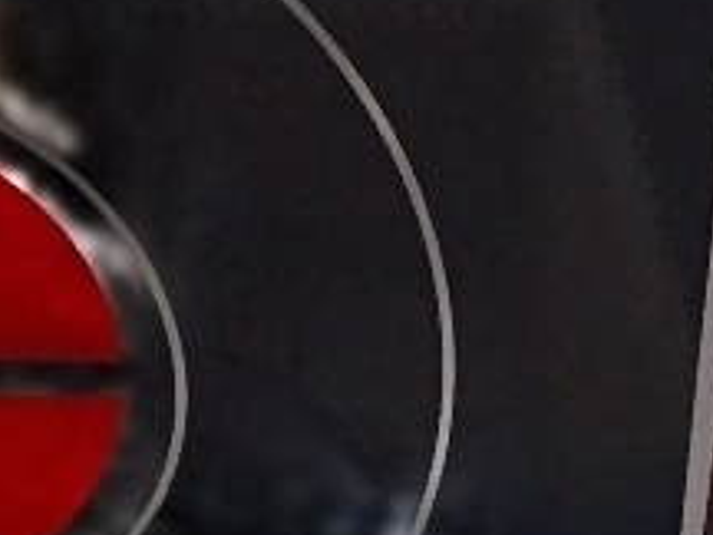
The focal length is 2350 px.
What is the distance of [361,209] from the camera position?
204mm

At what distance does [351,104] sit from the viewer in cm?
20.0

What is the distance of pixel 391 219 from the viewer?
8.07 inches

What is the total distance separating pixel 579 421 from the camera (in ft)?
0.703

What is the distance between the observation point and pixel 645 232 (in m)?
0.206

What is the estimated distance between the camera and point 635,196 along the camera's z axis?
0.205 meters

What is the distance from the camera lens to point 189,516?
0.218 m

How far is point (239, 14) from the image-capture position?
196 mm

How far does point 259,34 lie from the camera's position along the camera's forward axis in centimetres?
19.7
